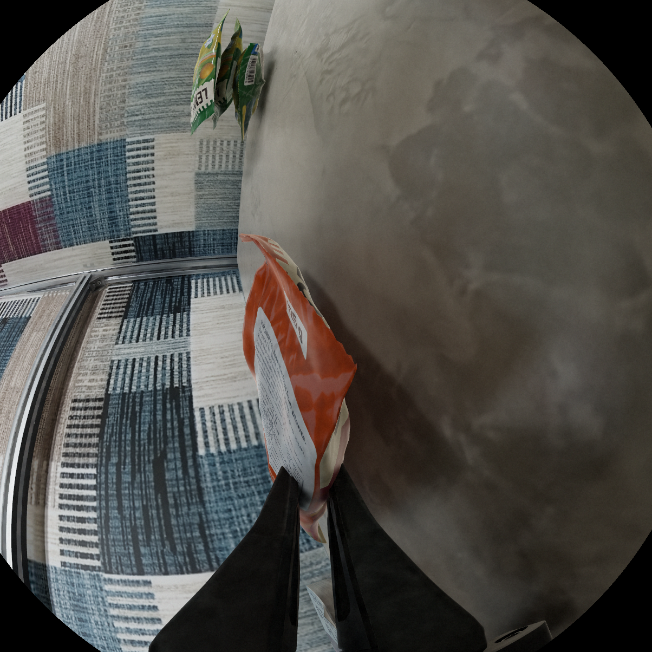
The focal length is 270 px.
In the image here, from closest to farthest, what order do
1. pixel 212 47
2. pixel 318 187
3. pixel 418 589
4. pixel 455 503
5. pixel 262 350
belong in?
pixel 418 589 < pixel 455 503 < pixel 262 350 < pixel 318 187 < pixel 212 47

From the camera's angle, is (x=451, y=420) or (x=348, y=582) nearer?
(x=348, y=582)

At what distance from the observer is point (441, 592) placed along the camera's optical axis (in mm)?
30

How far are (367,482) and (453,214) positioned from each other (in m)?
0.116

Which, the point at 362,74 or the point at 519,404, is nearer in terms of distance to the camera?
the point at 519,404

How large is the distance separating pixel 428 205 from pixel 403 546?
130 millimetres

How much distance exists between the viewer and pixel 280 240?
0.686 ft

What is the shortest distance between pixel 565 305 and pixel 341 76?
0.139 metres

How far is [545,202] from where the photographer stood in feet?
0.121

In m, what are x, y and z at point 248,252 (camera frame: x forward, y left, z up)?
(0.380, 0.116, 0.111)

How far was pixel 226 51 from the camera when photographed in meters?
0.192

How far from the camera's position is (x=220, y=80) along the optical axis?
21.2 centimetres

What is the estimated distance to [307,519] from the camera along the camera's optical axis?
91 mm

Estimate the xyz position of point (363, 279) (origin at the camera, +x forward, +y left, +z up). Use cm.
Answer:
(10.4, -1.5, 1.8)

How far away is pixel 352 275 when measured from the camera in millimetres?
111

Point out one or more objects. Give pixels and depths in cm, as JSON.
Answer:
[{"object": "green snack bag", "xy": [208, 50], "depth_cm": 16.7}]

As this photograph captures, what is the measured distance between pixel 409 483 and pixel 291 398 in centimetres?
6.0

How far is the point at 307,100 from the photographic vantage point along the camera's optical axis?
0.440 ft
